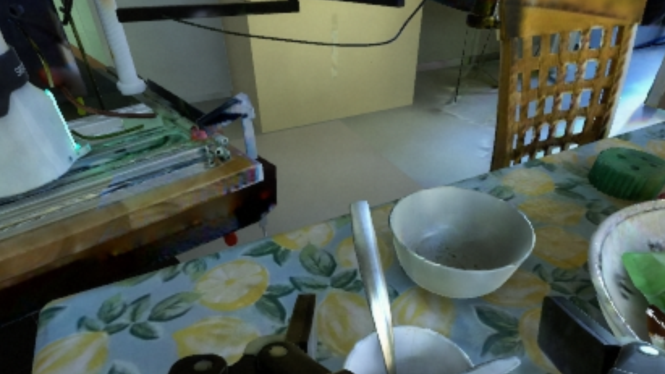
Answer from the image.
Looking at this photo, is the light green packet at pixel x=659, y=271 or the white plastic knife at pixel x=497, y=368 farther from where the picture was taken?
the light green packet
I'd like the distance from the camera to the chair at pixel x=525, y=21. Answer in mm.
about 827 millimeters
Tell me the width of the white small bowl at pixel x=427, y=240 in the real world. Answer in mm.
about 140 millimeters
